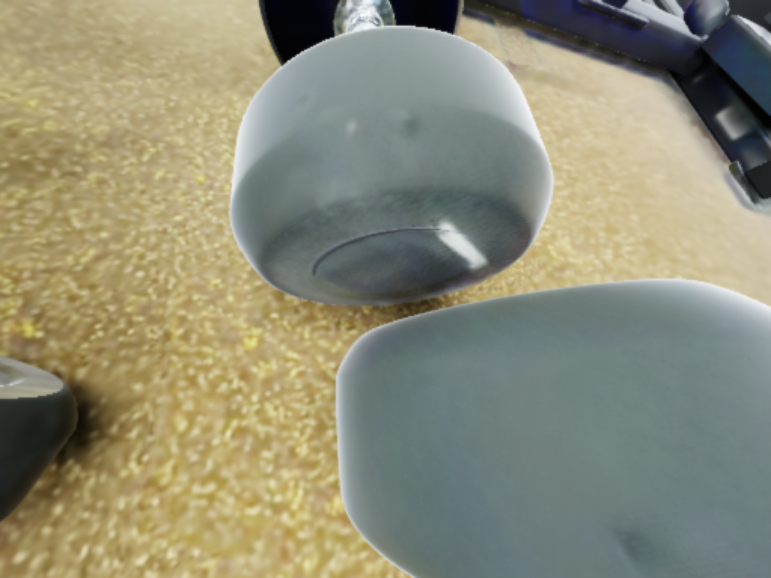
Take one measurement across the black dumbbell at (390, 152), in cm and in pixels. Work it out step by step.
Real size ~ 10.4 cm
Edges: (234, 152), (546, 152)
Size in pixels = 546 - 234 = 312 px
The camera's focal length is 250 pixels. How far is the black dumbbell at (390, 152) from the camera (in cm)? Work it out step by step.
Depth = focal length * real size / size in pixels = 250 * 10.4 / 312 = 8.3 cm
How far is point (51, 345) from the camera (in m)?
0.143
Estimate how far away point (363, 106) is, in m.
0.067
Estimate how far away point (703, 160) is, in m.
0.477
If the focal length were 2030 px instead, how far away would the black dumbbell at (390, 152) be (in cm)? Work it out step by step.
Depth = focal length * real size / size in pixels = 2030 * 10.4 / 312 = 67.7 cm
